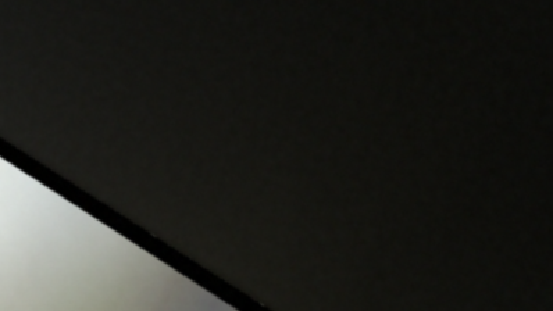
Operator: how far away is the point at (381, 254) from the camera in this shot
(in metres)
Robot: Its depth is about 3.40m.
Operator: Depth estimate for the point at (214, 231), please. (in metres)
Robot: Estimated at 3.78m.
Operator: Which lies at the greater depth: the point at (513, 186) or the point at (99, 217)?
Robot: The point at (99, 217) is further.
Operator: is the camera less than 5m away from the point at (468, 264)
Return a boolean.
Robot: true
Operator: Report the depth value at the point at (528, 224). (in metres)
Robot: Roughly 3.02m.
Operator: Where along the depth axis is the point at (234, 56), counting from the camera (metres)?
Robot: Its depth is about 3.24m.
